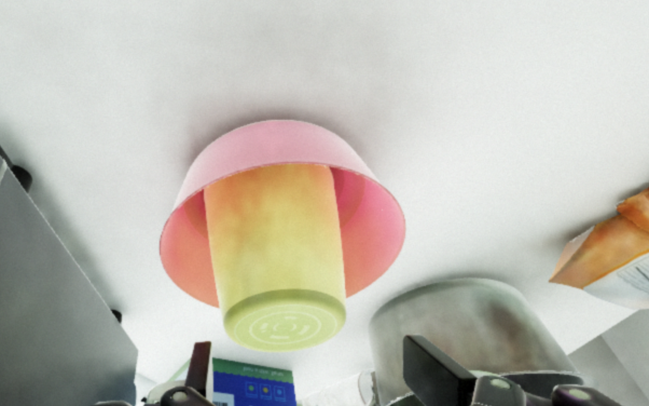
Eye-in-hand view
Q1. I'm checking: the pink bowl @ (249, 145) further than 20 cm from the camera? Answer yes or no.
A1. No.

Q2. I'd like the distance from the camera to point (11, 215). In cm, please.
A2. Approximately 13.1 cm.

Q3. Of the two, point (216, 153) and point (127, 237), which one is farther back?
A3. Point (127, 237).

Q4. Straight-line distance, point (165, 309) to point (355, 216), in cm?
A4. Approximately 18.4 cm.

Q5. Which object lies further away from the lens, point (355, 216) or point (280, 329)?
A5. Point (355, 216).

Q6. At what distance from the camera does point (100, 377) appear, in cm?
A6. Approximately 20.2 cm.

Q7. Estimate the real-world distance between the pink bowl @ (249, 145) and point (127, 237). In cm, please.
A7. Approximately 12.4 cm.

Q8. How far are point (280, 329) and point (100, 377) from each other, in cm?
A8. Approximately 14.9 cm.

